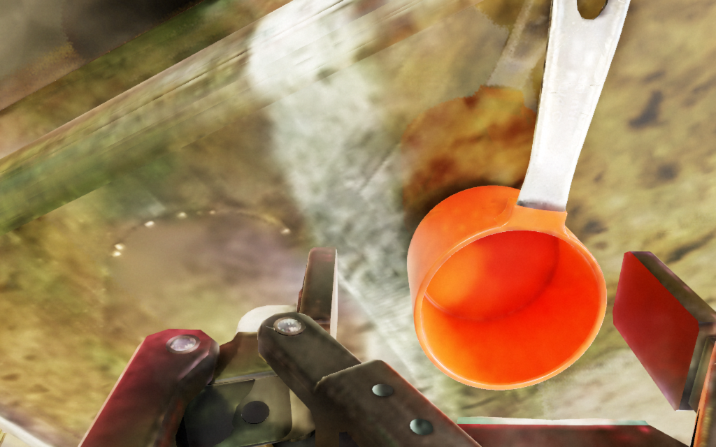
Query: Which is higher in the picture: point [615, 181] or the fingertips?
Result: Point [615, 181] is higher in the picture.
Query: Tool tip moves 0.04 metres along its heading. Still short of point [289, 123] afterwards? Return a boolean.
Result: false
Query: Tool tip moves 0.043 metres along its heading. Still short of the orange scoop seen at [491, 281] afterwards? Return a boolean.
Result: false
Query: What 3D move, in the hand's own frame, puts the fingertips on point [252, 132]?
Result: It's 0.061 metres to the left, 0.032 metres up and 0.024 metres forward in the gripper's frame.
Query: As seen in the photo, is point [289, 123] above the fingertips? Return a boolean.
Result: True.
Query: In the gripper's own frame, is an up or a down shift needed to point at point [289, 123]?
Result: To aim directly at point [289, 123], the end effector must shift, in its own frame, up.
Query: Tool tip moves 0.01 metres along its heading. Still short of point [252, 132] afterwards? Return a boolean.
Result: true
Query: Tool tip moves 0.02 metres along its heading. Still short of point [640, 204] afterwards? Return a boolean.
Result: true
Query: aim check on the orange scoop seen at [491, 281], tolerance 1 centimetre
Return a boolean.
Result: false
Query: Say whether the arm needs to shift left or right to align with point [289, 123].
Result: Pretty sure it's left.
